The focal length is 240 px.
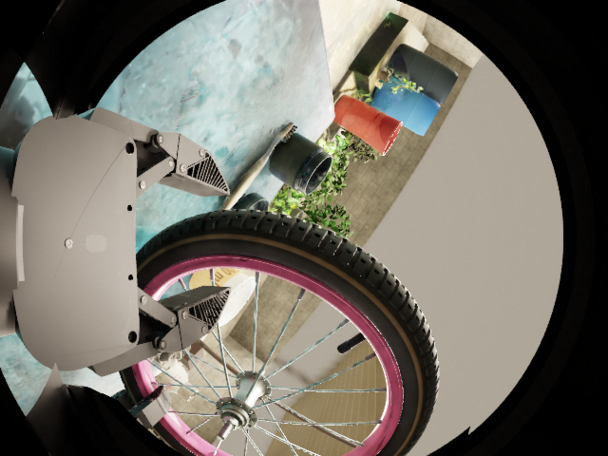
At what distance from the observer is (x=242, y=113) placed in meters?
0.257

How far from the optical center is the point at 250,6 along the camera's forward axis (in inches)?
5.79

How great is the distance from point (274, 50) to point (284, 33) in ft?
0.079

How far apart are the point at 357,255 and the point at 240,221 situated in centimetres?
9.7

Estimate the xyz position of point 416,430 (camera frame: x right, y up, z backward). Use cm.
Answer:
(11.2, -20.1, -15.9)

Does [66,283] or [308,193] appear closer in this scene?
[66,283]

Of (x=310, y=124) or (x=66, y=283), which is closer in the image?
(x=66, y=283)

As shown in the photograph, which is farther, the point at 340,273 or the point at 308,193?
the point at 308,193

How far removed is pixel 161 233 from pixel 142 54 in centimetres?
16.4

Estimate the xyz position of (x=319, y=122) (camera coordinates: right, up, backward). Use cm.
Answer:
(3.2, 21.3, -45.1)

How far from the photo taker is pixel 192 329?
0.402ft

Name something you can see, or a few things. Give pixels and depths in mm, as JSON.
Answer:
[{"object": "pink rimmed bicycle wheel", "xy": [212, 234], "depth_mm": 193}, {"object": "dark green jar", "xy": [304, 169], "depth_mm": 368}, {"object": "beige toothbrush", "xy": [241, 186], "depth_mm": 342}]

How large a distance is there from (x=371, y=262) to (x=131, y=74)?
0.774 ft

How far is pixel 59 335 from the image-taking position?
0.035 metres

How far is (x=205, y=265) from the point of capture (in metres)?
0.204

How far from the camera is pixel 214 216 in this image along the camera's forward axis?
200 millimetres

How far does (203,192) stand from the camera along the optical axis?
0.552ft

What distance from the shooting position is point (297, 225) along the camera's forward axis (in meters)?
0.189
